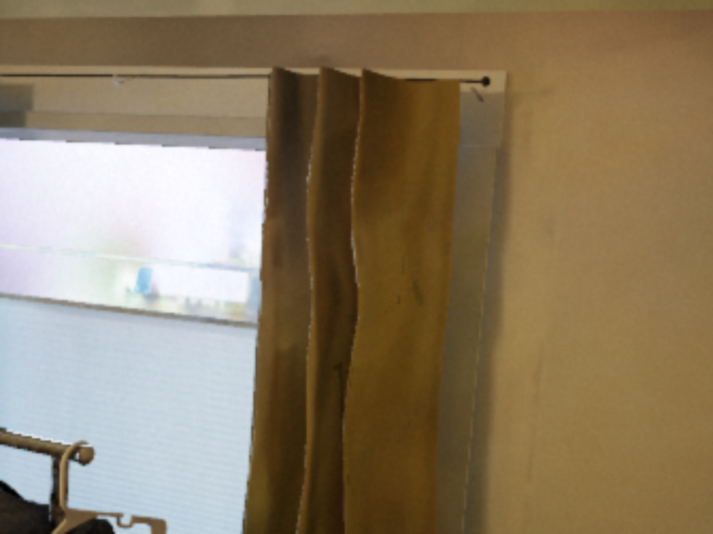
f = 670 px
1. Camera distance of the mustard-brown curtain at (335, 526)? (Unit: metres) Tell me briefly.
Approximately 1.68 meters.
2. Camera distance of the white plastic hanger at (160, 526)? (Unit: metres) Tell me briefly.
Approximately 1.16 meters.
3. Camera distance of pixel (692, 313)? (Unit: metres) Tell me briefly.
Approximately 1.54 meters.
